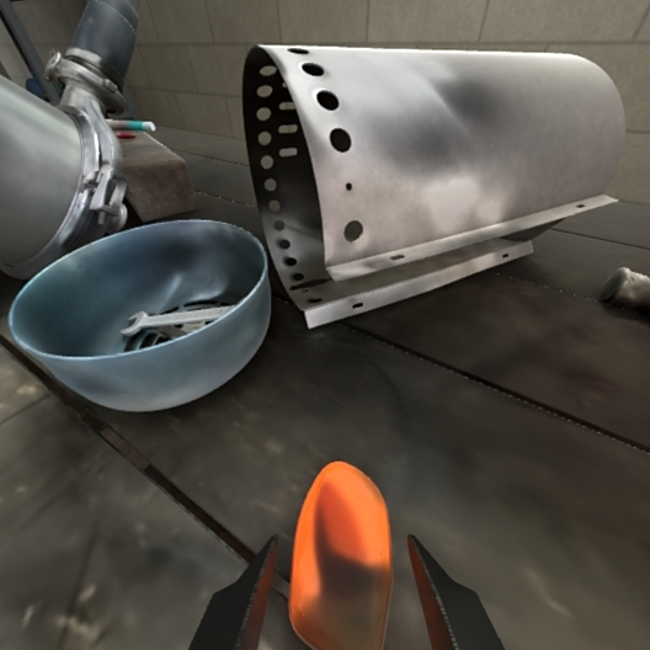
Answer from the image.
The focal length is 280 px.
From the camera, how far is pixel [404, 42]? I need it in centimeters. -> The depth is 89.7cm.
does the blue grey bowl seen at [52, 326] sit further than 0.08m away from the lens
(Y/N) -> Y.
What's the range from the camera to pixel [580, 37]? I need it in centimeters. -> Around 69.6cm.
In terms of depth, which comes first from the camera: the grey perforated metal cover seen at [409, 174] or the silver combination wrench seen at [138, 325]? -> The grey perforated metal cover, I think.
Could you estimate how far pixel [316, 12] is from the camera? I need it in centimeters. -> About 97.0cm from the camera.
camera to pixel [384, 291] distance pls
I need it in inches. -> Maybe 9.7in.
